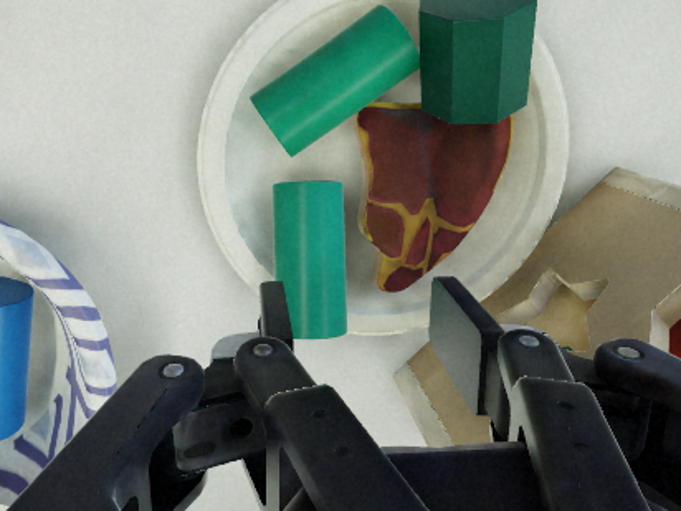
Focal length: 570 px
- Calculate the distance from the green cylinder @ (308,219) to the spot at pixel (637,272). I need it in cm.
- 12.0 cm.
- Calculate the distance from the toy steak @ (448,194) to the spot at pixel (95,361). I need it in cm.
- 15.6 cm.
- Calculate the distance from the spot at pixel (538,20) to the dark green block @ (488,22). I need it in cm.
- 7.0 cm.
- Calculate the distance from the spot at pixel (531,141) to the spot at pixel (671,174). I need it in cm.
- 7.8 cm.
